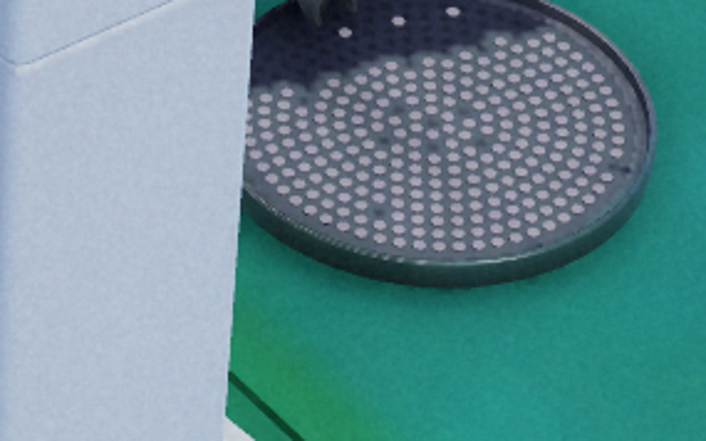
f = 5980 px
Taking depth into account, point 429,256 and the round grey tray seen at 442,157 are 3 cm apart.
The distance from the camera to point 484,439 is 127 cm.
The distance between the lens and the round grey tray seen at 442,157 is 133 cm.
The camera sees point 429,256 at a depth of 131 cm.
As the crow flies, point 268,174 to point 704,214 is 10 cm.
